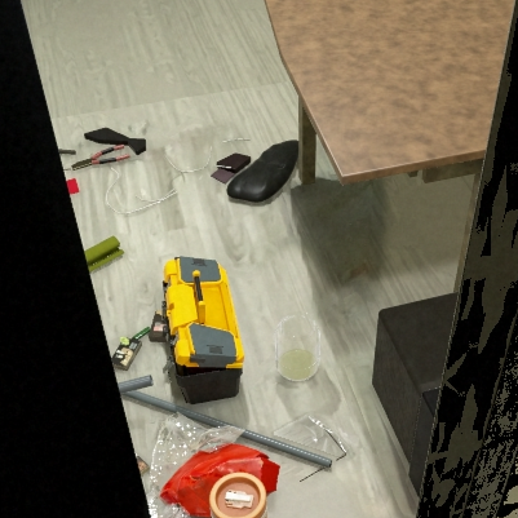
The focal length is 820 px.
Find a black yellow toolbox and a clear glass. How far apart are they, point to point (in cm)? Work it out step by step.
Black yellow toolbox: pixel (202, 321), depth ≈ 210.2 cm
Clear glass: pixel (290, 353), depth ≈ 214.6 cm
Gap in the image plane ≈ 23.9 cm
Depth gap = 214.6 - 210.2 = 4.4 cm
Straight-line distance = √(gap in the image plane² + depth gap²) = √(23.9² + 4.4²) = 24.3 cm
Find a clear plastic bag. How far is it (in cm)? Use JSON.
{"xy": [176, 441], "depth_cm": 206.4}
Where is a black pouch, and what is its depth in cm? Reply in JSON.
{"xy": [260, 185], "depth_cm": 275.8}
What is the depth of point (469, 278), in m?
1.049
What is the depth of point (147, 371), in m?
2.251
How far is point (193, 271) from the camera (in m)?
2.224
